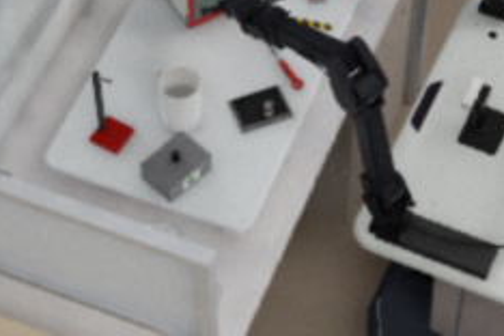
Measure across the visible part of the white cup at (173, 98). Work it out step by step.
Actual span ≈ 8.0 cm
Opposite edges: (159, 98), (200, 98)
Span in the image = 200 - 159 = 41 px
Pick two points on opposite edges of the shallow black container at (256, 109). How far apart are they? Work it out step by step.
Actual span ≈ 11.0 cm
Opposite edges: (235, 117), (286, 100)
Span in the image = sqrt((286 - 235)^2 + (117 - 100)^2) = 54 px
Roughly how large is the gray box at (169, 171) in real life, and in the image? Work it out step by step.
Actual span ≈ 12.3 cm
Opposite edges: (151, 187), (200, 146)
Span in the image = sqrt((200 - 151)^2 + (187 - 146)^2) = 64 px
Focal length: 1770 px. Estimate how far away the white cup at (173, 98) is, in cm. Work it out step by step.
Distance = focal length * actual span / span in the image = 1770 * 8.0 / 41 = 345.4 cm
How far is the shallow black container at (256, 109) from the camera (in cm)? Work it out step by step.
Distance = focal length * actual span / span in the image = 1770 * 11.0 / 54 = 360.6 cm
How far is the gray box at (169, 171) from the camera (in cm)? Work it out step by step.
Distance = focal length * actual span / span in the image = 1770 * 12.3 / 64 = 340.2 cm
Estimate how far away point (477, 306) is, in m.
3.855
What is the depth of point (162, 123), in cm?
355.2
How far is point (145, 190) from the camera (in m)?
3.451
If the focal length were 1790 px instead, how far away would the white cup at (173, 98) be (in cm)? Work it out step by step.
Distance = focal length * actual span / span in the image = 1790 * 8.0 / 41 = 349.3 cm
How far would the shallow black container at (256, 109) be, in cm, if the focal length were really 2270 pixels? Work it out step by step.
Distance = focal length * actual span / span in the image = 2270 * 11.0 / 54 = 462.4 cm
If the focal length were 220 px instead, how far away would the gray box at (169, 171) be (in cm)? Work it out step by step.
Distance = focal length * actual span / span in the image = 220 * 12.3 / 64 = 42.3 cm
